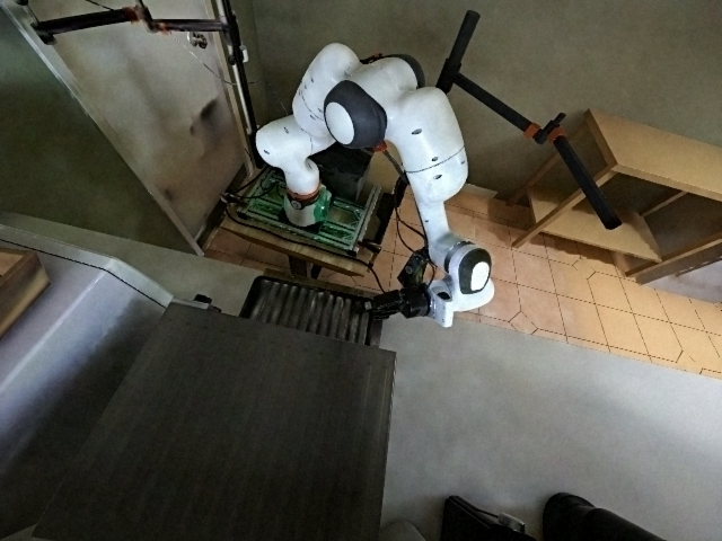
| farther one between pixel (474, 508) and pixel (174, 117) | Pixel (174, 117) |
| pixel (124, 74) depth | 964 mm |
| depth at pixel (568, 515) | 559 mm |
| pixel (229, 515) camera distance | 322 mm |
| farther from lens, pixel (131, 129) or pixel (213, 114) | Pixel (213, 114) |
